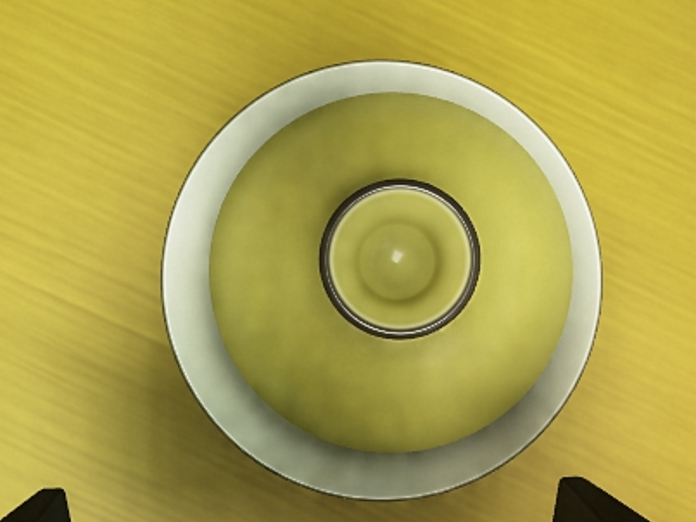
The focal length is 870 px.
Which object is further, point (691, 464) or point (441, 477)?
point (691, 464)

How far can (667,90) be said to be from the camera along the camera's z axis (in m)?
0.25

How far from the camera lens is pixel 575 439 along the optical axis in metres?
0.24

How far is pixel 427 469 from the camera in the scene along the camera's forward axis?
0.18 m

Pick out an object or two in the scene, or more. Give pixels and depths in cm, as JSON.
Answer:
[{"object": "yellow teacup lid", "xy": [455, 287], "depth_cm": 15.2}]

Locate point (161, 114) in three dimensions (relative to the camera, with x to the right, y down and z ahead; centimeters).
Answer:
(-5.2, -4.0, 24.0)

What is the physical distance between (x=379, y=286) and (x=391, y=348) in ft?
0.04

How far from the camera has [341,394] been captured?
170mm

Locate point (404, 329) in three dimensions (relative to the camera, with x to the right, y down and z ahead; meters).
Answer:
(0.010, 0.012, 0.150)

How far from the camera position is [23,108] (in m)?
0.24

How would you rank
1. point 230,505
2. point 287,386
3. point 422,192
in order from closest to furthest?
point 422,192, point 287,386, point 230,505

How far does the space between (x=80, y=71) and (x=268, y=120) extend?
0.09 metres

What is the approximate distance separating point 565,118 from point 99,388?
0.485 ft

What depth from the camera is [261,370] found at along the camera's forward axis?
17.6cm

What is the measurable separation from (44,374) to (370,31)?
0.428 ft

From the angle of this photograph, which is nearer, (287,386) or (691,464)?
(287,386)

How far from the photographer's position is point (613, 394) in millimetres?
238

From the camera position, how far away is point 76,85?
240mm
